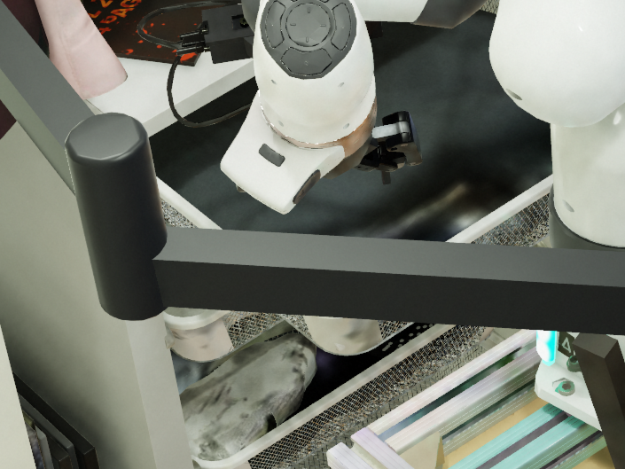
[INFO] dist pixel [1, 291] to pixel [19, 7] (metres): 0.58
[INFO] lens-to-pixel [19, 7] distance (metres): 2.19
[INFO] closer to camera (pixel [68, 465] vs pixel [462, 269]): pixel [462, 269]
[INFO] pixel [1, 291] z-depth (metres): 2.72
